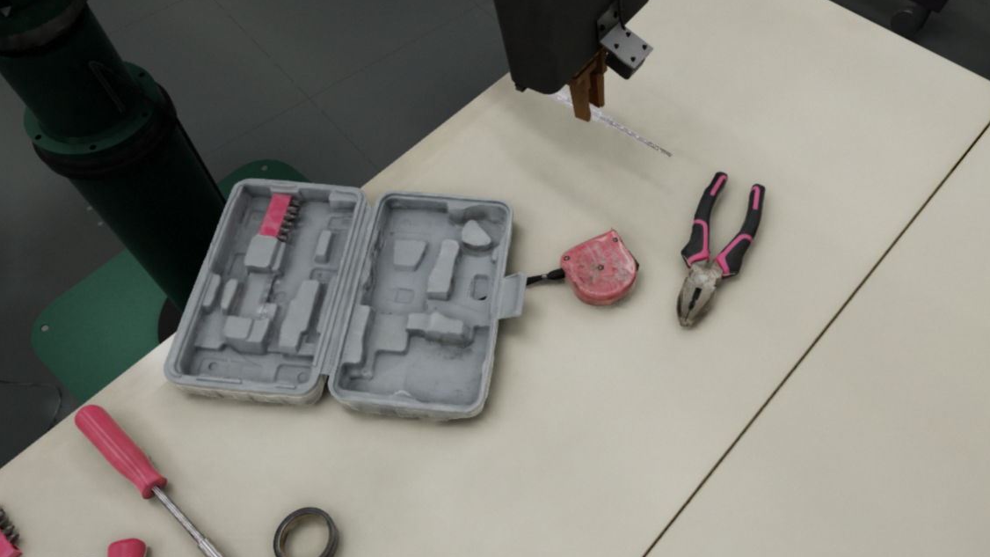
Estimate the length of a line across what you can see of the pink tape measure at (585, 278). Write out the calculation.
Physical span ≈ 5.7 cm
Endpoints: (565, 250), (604, 306)
Span in pixels = sqrt((604 - 565)^2 + (306 - 250)^2) = 68 px
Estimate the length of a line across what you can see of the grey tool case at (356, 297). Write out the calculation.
Physical span ≈ 26.4 cm
Endpoints: (196, 280), (520, 315)
Span in pixels = sqrt((520 - 196)^2 + (315 - 280)^2) = 326 px
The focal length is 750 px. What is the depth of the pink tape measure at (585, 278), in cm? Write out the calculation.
Depth = focal length * physical span / span in pixels = 750 * 5.7 / 68 = 62.9 cm
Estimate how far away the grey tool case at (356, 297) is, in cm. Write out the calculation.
Depth = focal length * physical span / span in pixels = 750 * 26.4 / 326 = 60.7 cm
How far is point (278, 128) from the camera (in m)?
1.70
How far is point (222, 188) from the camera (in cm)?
130.2
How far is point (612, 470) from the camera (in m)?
0.55
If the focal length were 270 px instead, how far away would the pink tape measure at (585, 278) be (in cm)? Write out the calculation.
Depth = focal length * physical span / span in pixels = 270 * 5.7 / 68 = 22.6 cm
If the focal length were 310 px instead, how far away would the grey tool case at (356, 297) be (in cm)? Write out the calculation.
Depth = focal length * physical span / span in pixels = 310 * 26.4 / 326 = 25.1 cm
